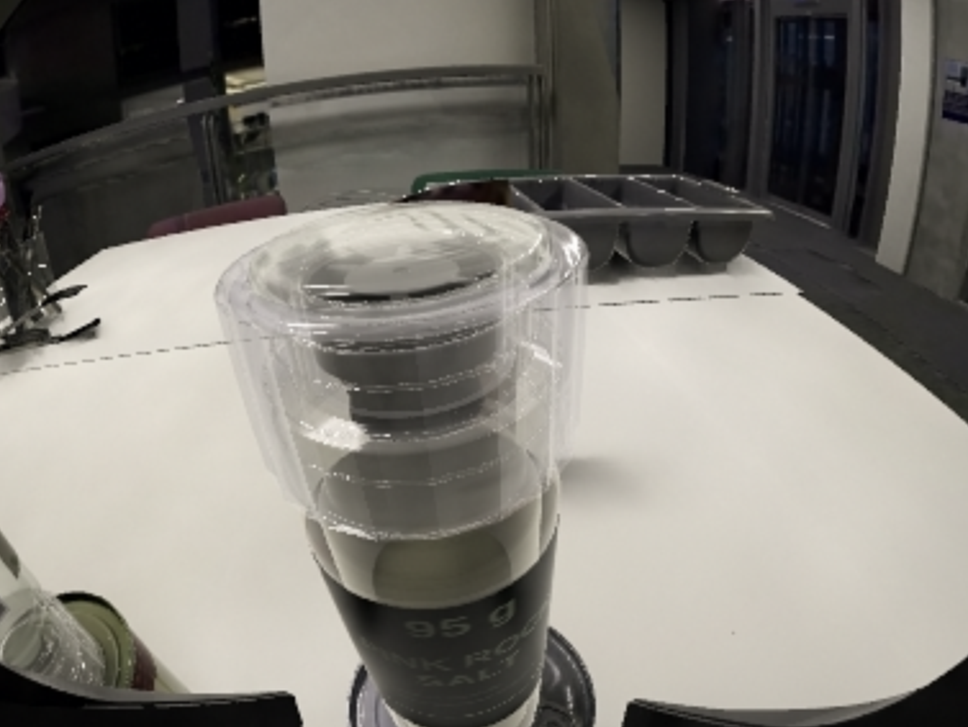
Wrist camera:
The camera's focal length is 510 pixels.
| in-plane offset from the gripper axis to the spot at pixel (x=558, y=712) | Right by 0.028m, down by 0.031m. |
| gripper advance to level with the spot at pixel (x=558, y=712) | 0.029m. |
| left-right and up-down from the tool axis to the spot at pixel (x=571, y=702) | Right by 0.032m, down by 0.030m. |
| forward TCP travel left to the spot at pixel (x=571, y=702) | 0.032m. |
